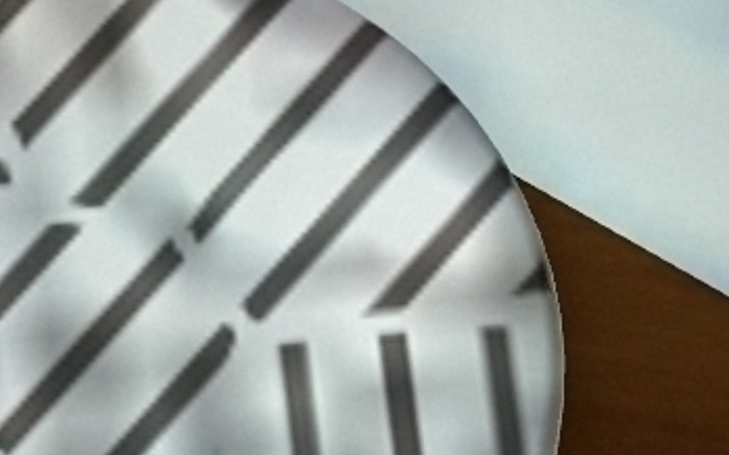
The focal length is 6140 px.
Operator: Distance of point (619,280) from camera < 39 centimetres? (yes/no)
Robot: no
Operator: How much distance separates the camera from point (203,17)? A rough figure will do.
Robot: From the look of it, point (203,17) is 71 centimetres from the camera.
Operator: Please report the distance between the lens and point (72,61). A rough figure will do.
Robot: The z-distance from the camera to point (72,61) is 71 centimetres.
Operator: the depth at point (629,272)? A rough figure will do.
Robot: Point (629,272) sits 74 centimetres from the camera.
Operator: So how far away from us is point (65,334) in this picture? A rough figure will do.
Robot: The z-distance from the camera to point (65,334) is 69 centimetres.
Operator: Please report the distance between the lens and point (458,418). A rough figure will do.
Robot: From the viewpoint of this photo, point (458,418) is 69 centimetres away.
Operator: How far away from the viewer does point (707,410) sit? A rough figure will do.
Robot: The camera sees point (707,410) at a depth of 74 centimetres.
